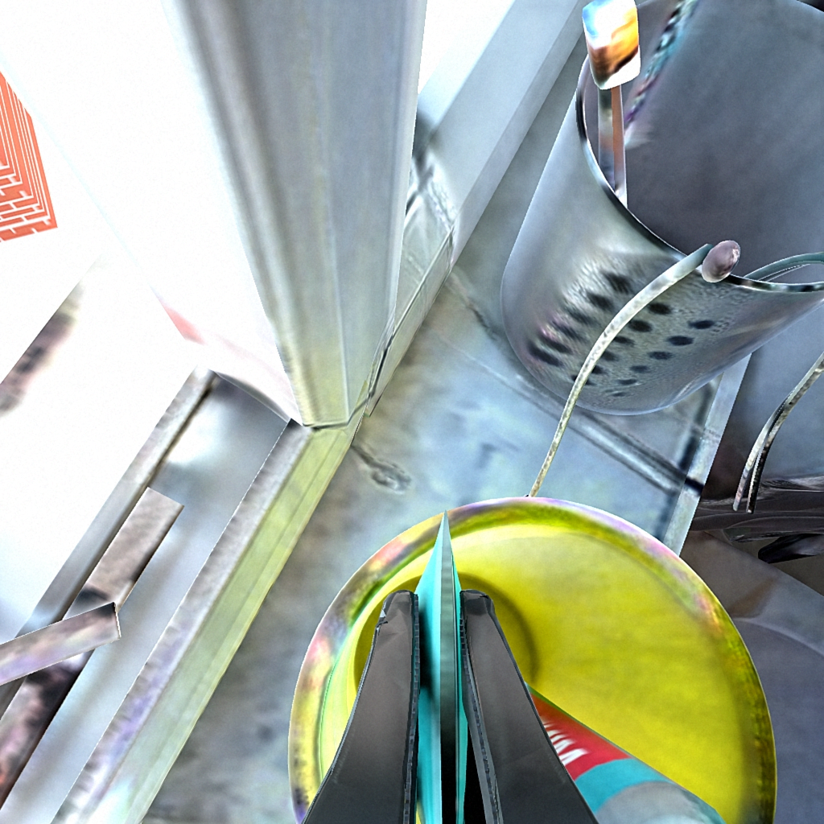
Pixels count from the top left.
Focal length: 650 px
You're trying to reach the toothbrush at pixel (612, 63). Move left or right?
right
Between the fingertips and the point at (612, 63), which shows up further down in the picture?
the fingertips
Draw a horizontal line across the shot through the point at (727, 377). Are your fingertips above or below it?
below
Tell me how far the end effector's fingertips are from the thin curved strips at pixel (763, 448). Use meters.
around 0.199m
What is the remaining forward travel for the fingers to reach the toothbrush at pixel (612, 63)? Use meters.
around 0.124m
